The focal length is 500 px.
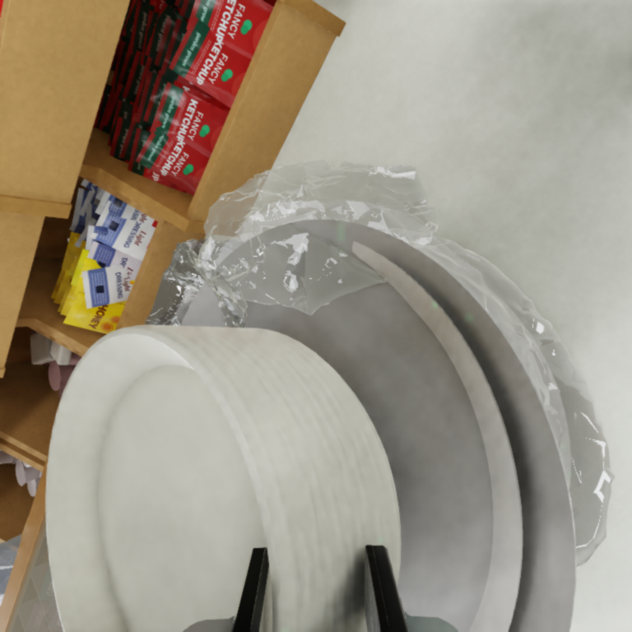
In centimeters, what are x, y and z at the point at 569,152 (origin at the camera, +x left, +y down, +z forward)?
(-11.6, -7.5, 22.8)

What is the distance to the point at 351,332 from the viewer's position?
242 millimetres

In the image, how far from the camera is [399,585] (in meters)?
0.221

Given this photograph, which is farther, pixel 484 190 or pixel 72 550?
pixel 484 190

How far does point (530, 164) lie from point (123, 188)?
0.843 ft

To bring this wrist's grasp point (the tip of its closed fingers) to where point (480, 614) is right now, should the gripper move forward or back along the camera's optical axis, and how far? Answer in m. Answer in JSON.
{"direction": "forward", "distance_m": 0.043}

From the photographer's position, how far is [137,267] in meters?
0.407

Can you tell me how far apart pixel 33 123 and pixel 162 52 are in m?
0.120

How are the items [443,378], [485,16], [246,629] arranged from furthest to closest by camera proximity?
[485,16], [443,378], [246,629]

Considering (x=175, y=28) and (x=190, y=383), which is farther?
(x=175, y=28)

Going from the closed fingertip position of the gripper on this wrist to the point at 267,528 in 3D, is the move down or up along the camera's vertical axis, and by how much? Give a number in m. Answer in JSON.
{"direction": "up", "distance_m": 0.024}

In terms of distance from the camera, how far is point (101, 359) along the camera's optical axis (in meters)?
0.197

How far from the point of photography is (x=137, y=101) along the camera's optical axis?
1.135 feet

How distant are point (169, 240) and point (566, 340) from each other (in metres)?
0.284

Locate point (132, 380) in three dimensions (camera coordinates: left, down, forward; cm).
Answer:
(7.6, 2.7, 20.6)

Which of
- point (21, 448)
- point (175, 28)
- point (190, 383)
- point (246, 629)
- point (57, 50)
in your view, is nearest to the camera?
point (246, 629)

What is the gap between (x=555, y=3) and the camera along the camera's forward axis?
0.752ft

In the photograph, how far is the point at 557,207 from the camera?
0.760 feet

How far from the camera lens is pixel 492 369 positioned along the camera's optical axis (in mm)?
182

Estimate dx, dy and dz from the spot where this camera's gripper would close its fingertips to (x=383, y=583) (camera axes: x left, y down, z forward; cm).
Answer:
(-1.7, -0.9, -2.1)

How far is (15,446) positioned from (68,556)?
0.377 metres

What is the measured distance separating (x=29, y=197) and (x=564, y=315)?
0.920ft

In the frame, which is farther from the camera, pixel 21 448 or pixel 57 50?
pixel 21 448

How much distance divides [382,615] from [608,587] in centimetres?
16.6

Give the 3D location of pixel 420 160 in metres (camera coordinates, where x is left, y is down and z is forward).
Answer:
(-0.059, -0.087, 0.278)

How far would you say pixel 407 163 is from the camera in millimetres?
284

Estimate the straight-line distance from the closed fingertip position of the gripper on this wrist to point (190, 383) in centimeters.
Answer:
7.8
